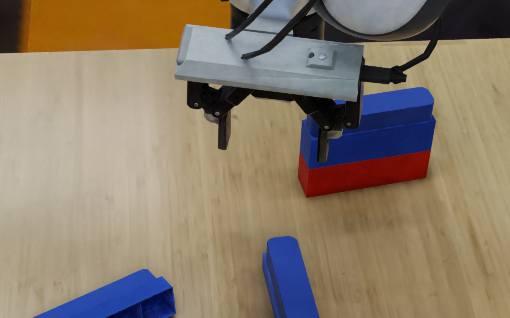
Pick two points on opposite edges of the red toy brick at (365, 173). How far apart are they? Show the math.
Real span ≈ 13.1 cm
Edge pixels: (297, 173), (426, 173)
Span in the image = 426 − 297 = 129 px
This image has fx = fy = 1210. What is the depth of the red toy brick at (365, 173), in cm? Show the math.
Distance = focal length × real span ÷ span in the image = 1210 × 13.1 ÷ 129 = 122.9 cm
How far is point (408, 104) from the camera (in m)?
1.153
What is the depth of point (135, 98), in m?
1.299
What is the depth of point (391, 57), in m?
1.368
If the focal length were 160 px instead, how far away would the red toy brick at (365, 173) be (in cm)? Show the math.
Distance = focal length × real span ÷ span in the image = 160 × 13.1 ÷ 129 = 16.2 cm
